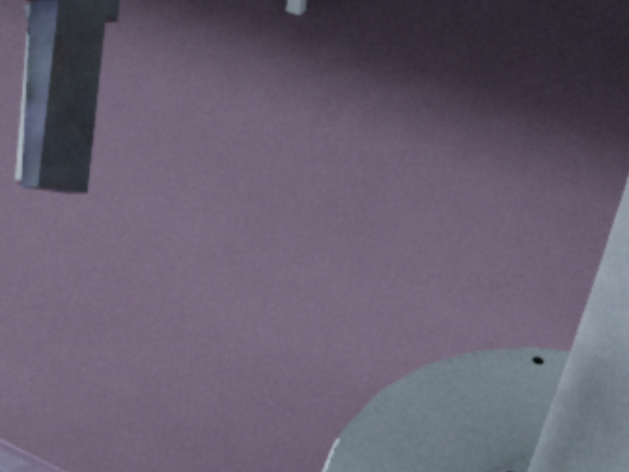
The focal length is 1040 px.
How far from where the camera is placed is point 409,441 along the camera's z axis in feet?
3.373

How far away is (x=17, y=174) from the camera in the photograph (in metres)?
0.225

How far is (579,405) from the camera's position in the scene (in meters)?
0.797

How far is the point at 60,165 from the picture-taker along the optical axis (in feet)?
0.745

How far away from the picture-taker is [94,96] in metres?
0.235

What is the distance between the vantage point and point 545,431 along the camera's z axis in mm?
863

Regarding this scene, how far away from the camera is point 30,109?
22.4cm

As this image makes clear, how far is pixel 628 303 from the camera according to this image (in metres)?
0.728
